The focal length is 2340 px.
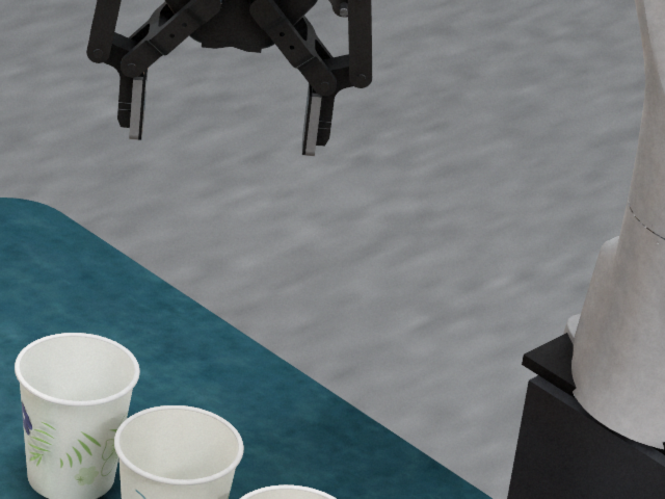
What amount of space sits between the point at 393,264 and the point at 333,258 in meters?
0.079

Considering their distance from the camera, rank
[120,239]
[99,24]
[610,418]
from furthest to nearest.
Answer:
1. [120,239]
2. [610,418]
3. [99,24]

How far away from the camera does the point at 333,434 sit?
1.487 m

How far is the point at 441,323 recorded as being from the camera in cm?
293.4

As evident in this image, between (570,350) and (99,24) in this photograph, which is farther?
(570,350)

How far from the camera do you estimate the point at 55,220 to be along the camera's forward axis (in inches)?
65.77

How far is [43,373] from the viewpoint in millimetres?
1408

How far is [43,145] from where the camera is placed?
3.210 metres

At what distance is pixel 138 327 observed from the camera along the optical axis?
1566mm

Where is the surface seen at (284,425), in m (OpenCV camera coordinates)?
(-0.031, 0.112, 1.489)

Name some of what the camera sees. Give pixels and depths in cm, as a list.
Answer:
- white paper cup (80, 431): 136.4 cm

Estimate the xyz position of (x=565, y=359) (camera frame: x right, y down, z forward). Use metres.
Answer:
(0.157, 0.074, 1.577)

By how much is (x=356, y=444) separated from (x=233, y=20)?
37.6 cm

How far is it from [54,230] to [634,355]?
1.408 ft

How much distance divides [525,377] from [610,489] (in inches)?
51.63

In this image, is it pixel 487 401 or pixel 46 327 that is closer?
pixel 46 327

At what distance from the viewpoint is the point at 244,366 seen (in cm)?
154.1

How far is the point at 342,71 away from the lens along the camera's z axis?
1.220m
